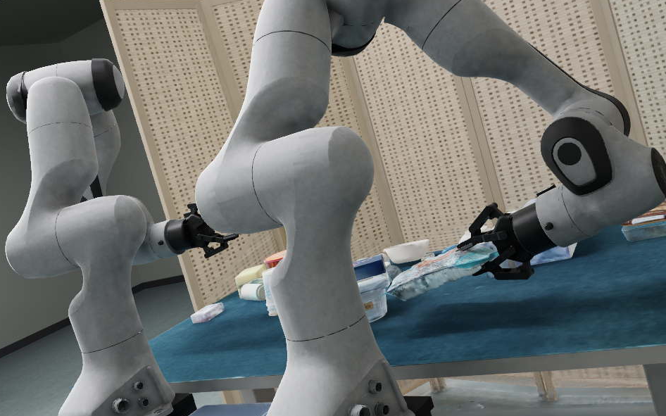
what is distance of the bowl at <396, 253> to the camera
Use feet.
5.6
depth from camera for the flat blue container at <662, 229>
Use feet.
4.2
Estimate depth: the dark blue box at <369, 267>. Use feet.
4.5
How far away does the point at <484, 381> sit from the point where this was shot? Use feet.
8.4
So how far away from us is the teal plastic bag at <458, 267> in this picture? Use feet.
3.6
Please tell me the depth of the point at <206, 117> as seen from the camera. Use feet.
7.5
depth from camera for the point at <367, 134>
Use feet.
8.6
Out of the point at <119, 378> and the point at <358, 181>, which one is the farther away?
point at <119, 378>
